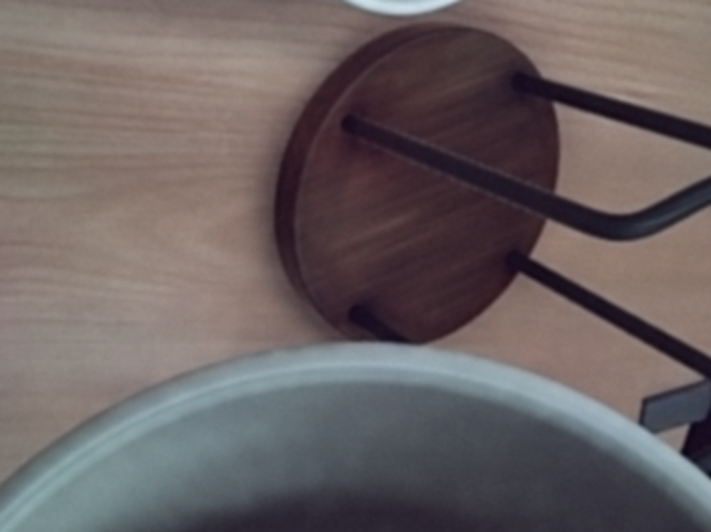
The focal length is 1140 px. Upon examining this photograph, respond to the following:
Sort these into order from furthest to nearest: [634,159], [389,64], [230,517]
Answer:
[634,159], [389,64], [230,517]

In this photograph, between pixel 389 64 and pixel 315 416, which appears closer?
pixel 315 416

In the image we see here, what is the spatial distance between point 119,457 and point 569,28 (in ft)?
1.084

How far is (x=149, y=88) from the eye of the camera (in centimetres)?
31.0

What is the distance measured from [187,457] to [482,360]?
2.7 cm

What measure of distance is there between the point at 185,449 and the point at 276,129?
9.85 inches

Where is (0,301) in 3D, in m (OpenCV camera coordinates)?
(-0.095, 0.010, 0.307)

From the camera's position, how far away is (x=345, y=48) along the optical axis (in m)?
0.341

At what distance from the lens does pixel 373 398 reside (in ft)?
0.300

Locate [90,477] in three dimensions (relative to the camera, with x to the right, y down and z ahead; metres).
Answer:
(-0.020, 0.016, 0.088)

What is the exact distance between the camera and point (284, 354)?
0.088 meters

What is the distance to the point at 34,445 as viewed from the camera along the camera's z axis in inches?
12.93

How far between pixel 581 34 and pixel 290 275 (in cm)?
13.5

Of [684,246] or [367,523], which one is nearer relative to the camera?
[367,523]

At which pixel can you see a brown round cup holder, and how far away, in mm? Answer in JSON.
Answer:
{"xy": [403, 226], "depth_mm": 361}

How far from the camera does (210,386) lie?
3.42 inches

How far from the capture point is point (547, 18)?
15.09 inches

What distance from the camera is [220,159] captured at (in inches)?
13.00
